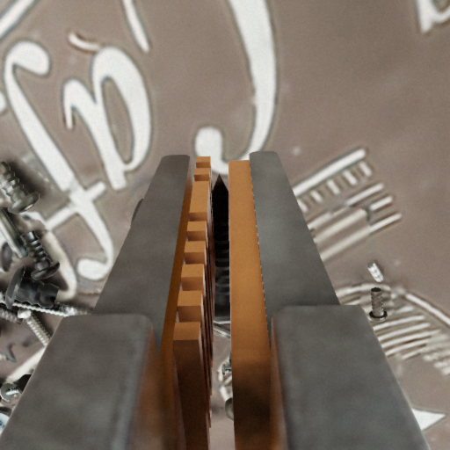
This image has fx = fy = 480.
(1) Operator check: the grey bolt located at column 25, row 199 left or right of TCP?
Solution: left
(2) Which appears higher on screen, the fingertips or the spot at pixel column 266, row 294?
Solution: the fingertips
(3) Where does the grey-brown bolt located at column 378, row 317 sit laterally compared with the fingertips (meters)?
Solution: 0.043 to the right
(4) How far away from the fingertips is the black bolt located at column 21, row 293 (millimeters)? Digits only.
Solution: 92
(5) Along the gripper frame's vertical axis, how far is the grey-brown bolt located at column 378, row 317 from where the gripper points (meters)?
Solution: 0.057 down
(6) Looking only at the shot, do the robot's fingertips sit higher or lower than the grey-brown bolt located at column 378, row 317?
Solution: higher
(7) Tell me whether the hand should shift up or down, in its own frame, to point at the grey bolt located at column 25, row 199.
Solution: down
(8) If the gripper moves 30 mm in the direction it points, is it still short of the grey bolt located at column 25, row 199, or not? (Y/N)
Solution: Y
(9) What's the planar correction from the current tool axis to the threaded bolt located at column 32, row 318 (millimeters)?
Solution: 60 to the left / 69 down
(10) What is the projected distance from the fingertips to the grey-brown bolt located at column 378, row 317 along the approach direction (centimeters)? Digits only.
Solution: 3.8
